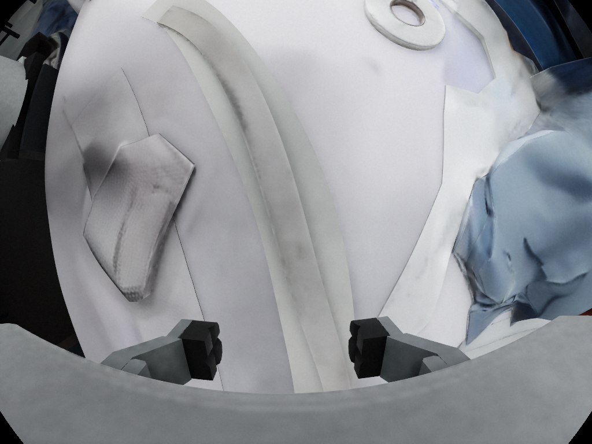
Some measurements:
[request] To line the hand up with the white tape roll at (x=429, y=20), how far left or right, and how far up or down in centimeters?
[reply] Right: 14.9 cm / up: 25.2 cm.
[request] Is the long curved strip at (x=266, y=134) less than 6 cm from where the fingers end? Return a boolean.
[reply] False
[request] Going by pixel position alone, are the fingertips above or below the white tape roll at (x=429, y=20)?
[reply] Below.
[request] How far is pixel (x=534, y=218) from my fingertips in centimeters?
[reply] 23.9 cm.
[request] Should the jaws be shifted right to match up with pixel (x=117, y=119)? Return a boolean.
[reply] False
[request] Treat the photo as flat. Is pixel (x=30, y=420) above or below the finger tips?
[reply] Below.
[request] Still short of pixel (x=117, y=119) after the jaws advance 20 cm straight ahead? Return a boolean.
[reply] False
